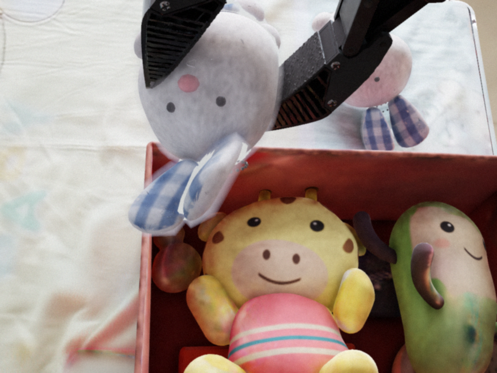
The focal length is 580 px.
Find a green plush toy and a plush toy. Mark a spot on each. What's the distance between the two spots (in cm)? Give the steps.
Green plush toy: pixel (461, 304), depth ≈ 39.7 cm
Plush toy: pixel (231, 83), depth ≈ 27.5 cm
Offset in the image plane ≈ 19.9 cm
Depth offset = 39.7 − 27.5 = 12.2 cm
Straight-line distance = √(offset in the image plane² + depth offset²) = √(19.9² + 12.2²) = 23.3 cm
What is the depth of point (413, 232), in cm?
42.9
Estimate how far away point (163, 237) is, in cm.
45.2
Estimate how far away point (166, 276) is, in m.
0.429
